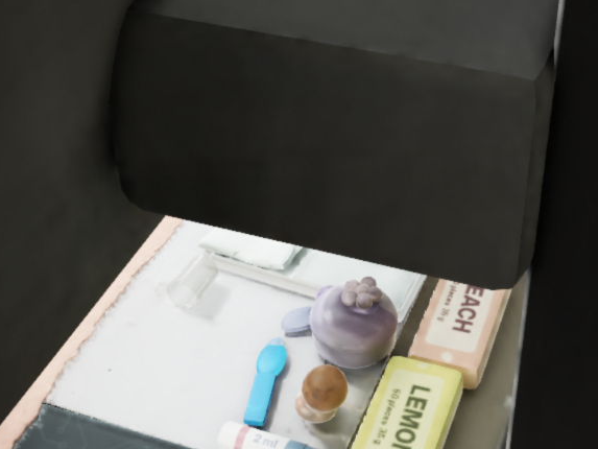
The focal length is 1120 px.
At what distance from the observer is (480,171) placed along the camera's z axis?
26.5cm

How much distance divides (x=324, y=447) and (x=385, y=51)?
32.2 centimetres

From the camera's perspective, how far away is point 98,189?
0.329m

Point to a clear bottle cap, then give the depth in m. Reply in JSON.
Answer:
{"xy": [193, 277], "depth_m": 0.611}

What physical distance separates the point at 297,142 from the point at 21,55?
0.076 m

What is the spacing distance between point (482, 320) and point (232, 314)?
13.6 cm

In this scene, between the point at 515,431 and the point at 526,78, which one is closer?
the point at 526,78

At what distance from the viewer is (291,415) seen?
0.559 meters

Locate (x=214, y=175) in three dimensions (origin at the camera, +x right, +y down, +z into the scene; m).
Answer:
(-0.022, -0.013, 0.299)

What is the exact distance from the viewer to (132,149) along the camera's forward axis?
30.5cm

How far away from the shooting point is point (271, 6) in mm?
271

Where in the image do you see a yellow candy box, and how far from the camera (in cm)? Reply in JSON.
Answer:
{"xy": [389, 442], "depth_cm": 52.3}

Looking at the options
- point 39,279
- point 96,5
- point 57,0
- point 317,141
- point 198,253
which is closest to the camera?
point 57,0

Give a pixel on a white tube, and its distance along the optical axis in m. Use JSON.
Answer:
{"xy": [231, 441], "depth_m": 0.530}

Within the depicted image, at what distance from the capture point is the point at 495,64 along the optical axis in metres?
0.250

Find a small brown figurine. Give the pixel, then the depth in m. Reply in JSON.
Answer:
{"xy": [315, 399], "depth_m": 0.531}

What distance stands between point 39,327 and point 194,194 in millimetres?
73

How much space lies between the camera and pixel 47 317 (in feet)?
1.133

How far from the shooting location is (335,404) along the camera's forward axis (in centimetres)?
53.3

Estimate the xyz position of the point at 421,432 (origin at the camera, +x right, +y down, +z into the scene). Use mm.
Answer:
(57, 98, 527)

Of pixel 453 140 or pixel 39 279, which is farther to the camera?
pixel 39 279

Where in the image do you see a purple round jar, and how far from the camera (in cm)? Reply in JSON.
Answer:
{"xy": [336, 325], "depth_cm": 56.7}

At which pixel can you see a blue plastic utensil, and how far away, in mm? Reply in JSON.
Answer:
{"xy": [274, 362], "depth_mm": 579}
